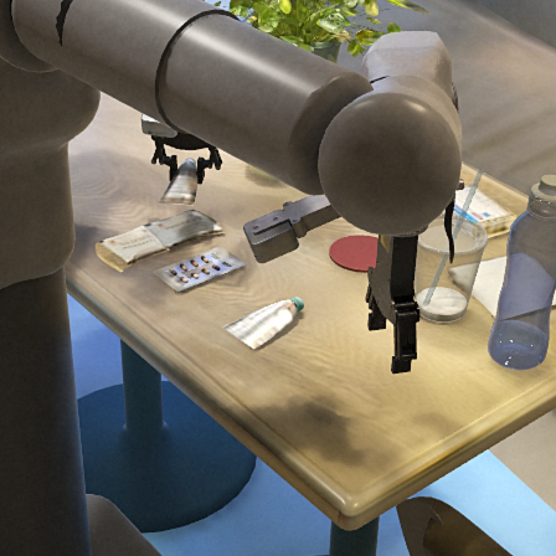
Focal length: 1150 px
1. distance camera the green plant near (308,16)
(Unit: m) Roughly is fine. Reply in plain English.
The green plant near (308,16) lies at roughly 1.9 m from the camera.
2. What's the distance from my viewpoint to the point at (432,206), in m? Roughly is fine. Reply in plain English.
The point at (432,206) lies at roughly 0.7 m from the camera.
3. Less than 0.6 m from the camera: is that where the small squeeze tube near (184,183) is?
no
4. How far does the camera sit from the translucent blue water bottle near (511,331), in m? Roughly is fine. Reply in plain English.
The range from the camera to the translucent blue water bottle near (511,331) is 1.3 m.
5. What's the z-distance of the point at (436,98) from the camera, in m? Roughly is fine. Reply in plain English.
The point at (436,98) appears at a camera distance of 0.7 m.
